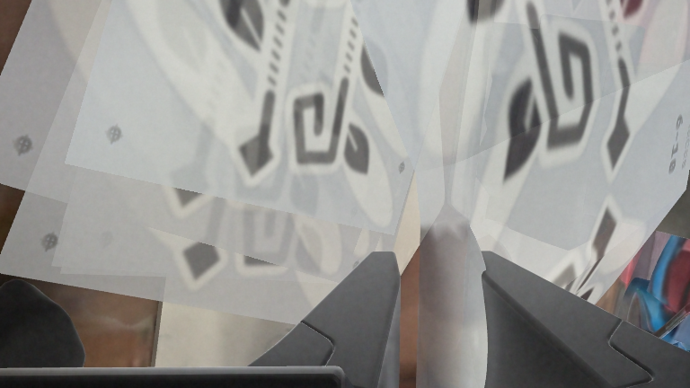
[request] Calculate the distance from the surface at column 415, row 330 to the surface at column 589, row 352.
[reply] They're about 0.240 metres apart.
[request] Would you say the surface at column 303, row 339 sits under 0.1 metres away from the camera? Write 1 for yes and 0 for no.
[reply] 1
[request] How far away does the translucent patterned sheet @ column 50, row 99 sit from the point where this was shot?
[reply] 0.149 metres from the camera.
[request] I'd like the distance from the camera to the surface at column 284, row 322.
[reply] Roughly 0.232 metres.
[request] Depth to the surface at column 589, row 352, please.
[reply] 0.070 metres from the camera.
